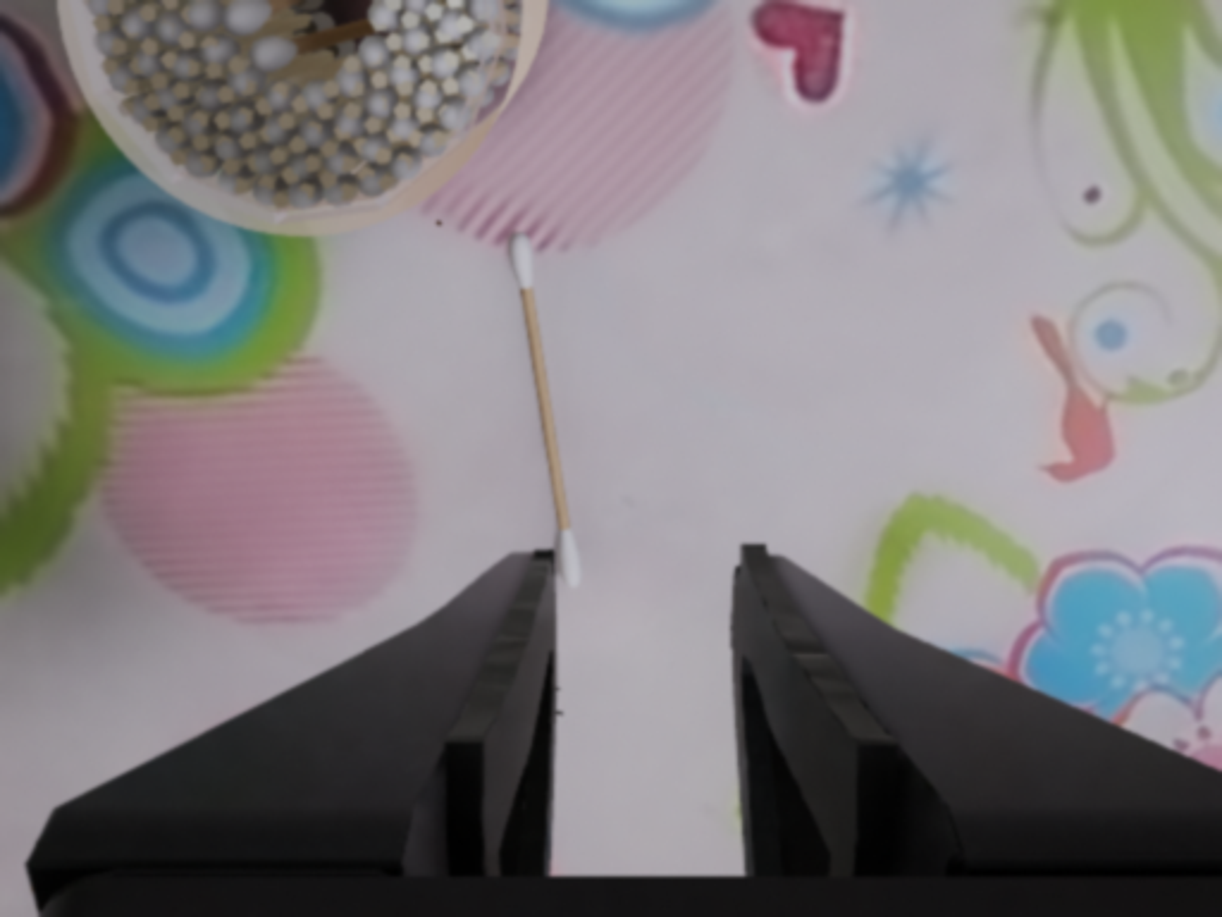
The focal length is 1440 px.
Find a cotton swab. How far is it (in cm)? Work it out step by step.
Position in the image: (526, 263)
Edges: (517, 232), (574, 586)
Size in the image = √((574 − 517)² + (586 − 232)²) = 359 px
Actual size ≈ 6.6 cm
Depth = focal length × actual size ÷ size in the image = 1440 × 6.6 ÷ 359 = 26.5 cm
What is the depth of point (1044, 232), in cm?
24.5
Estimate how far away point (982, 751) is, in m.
0.090
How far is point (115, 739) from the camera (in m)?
0.282
